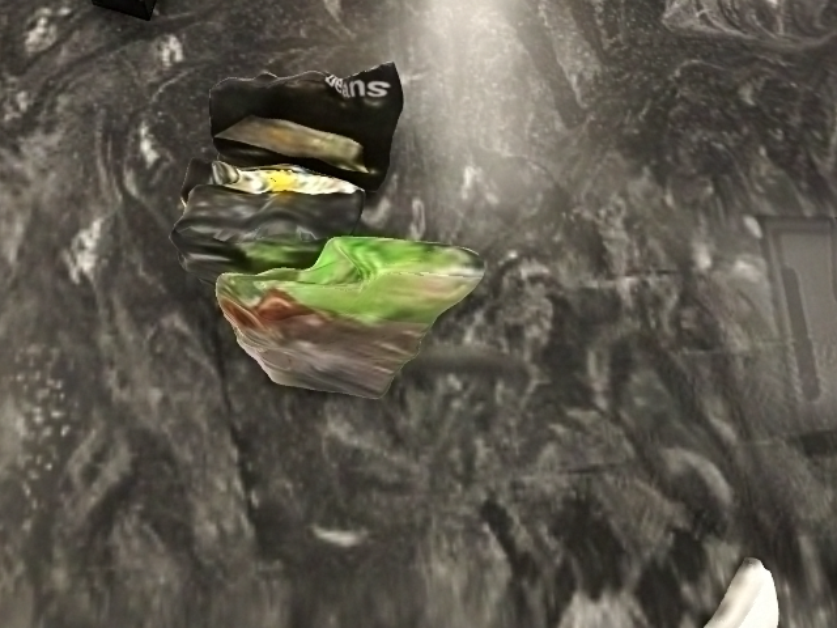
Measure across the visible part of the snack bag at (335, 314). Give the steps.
Actual span ~ 13.4 cm
Opposite edges: (219, 304), (433, 323)
Span in pixels = sqrt((433 - 219)**2 + (323 - 304)**2) = 215 px
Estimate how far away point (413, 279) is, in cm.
43.3
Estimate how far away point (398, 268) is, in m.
0.425
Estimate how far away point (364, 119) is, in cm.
55.5
